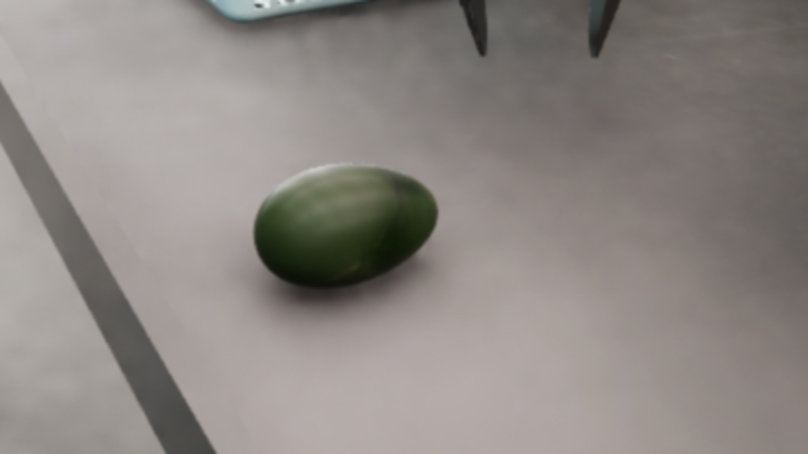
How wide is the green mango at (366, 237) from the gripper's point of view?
about 6 cm
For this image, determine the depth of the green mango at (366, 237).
about 50 cm
